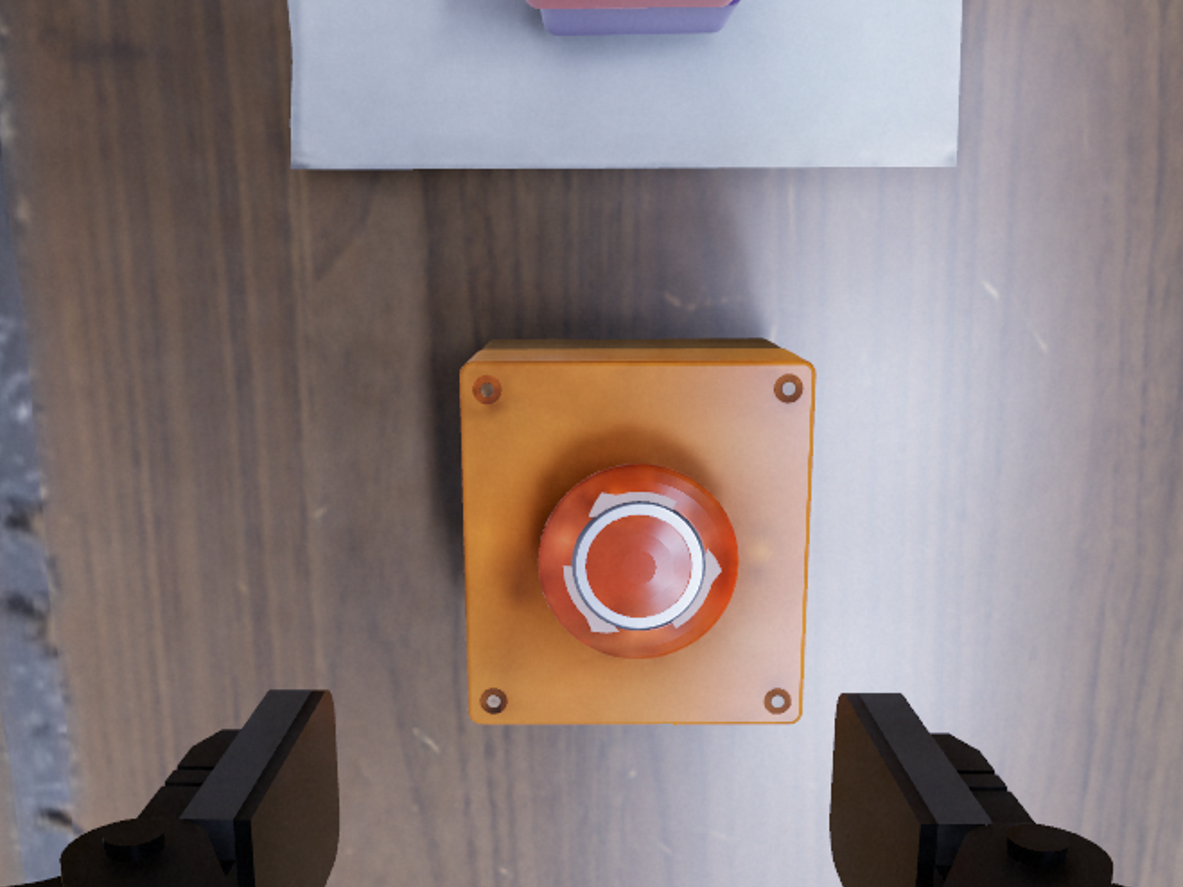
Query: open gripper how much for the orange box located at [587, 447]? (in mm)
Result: 70 millimeters
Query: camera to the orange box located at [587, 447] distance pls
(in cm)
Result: 26 centimeters
